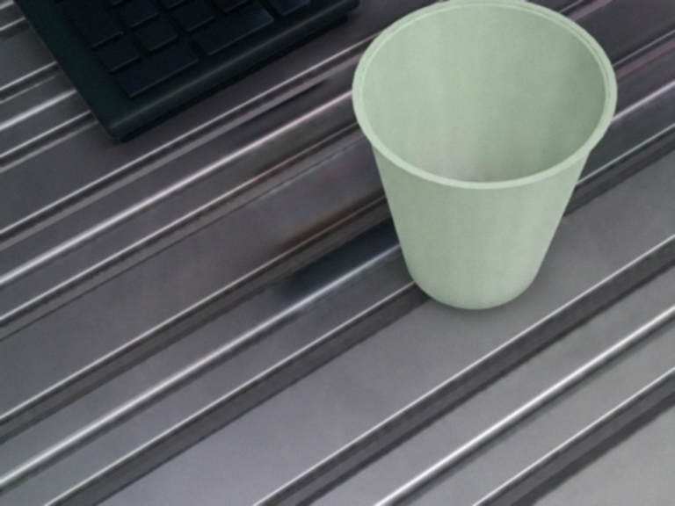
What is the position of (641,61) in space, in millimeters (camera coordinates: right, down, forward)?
(137, -87, 394)

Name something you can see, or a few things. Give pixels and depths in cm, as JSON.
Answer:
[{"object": "cup", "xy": [503, 121], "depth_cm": 31.5}]

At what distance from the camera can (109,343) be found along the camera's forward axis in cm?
32.9

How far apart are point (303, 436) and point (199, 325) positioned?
69 millimetres

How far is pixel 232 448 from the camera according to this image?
301mm

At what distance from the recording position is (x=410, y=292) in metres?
0.33

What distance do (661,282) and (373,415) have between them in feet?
0.38

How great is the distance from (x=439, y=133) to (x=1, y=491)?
0.20 m

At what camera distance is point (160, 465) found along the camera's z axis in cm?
30.1

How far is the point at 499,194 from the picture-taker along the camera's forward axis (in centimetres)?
24.6

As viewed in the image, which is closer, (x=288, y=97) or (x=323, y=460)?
(x=323, y=460)

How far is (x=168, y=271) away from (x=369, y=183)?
8.9 centimetres

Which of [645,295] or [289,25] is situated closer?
[645,295]

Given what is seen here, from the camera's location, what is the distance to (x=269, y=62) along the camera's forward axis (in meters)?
0.40

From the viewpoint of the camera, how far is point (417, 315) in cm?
32.2

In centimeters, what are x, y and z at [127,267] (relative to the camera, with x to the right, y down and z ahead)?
(-8.7, 0.6, 36.2)

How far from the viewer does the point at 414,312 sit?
12.73 inches

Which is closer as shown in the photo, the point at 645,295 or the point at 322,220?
the point at 645,295
